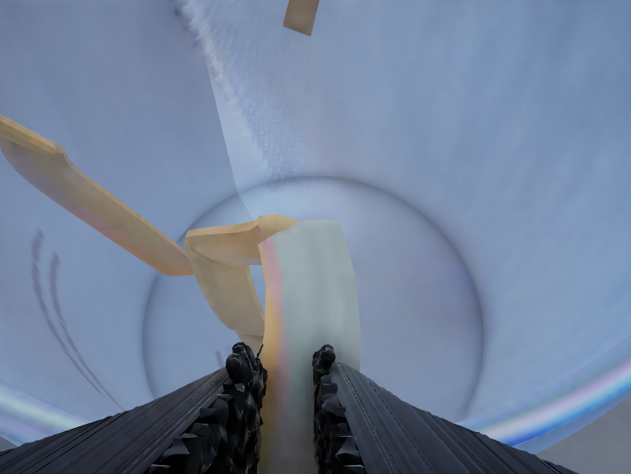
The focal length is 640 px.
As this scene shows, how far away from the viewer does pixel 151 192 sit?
0.46 m

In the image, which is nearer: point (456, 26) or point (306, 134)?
point (456, 26)

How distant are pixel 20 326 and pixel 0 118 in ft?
0.31

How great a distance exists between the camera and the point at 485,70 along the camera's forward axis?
380mm

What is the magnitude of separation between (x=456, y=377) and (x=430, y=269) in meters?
0.09

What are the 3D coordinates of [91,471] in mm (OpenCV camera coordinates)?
(-14, 15, 41)

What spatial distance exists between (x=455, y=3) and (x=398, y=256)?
0.715 ft

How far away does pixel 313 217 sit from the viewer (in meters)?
0.54

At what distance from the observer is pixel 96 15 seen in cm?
33.3

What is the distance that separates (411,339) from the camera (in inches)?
19.30

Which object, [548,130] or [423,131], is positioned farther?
[423,131]

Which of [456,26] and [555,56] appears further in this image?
[456,26]

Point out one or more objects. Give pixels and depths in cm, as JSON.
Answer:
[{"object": "bent yellow-tan strip", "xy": [72, 193], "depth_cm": 23.8}]

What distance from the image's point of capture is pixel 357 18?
1.325ft

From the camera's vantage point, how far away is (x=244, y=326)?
0.641ft

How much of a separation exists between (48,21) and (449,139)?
265 millimetres

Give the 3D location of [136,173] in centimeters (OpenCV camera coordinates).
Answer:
(-12.0, -4.3, 43.2)

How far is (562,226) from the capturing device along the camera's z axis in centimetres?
34.8
